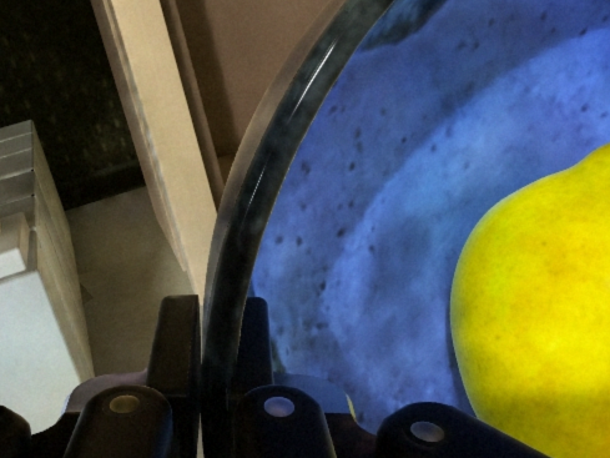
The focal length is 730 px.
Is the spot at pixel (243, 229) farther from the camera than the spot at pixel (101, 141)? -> no
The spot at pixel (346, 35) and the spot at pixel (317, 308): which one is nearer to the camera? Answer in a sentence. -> Between the spot at pixel (346, 35) and the spot at pixel (317, 308), the one that comes first in depth is the spot at pixel (346, 35).
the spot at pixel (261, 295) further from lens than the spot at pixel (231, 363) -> yes
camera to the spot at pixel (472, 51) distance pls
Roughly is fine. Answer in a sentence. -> The estimated depth of the spot at pixel (472, 51) from the camera is 17 cm.
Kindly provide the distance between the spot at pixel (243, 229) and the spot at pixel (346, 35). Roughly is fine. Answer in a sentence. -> The vector from the spot at pixel (243, 229) to the spot at pixel (346, 35) has a length of 3 cm.
